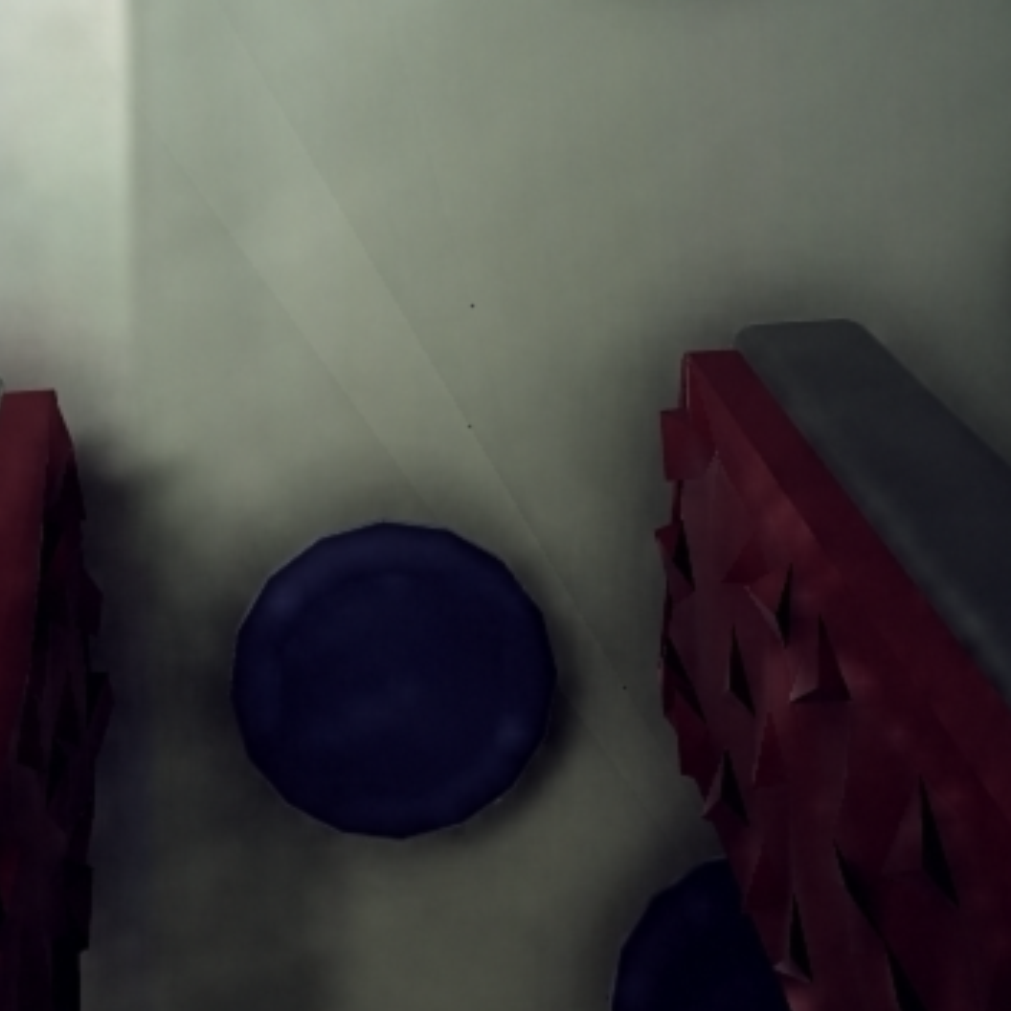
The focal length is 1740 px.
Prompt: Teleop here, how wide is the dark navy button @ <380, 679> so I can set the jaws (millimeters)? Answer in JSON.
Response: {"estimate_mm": 14}

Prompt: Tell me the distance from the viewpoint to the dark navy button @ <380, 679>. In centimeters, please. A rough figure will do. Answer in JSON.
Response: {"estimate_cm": 8}

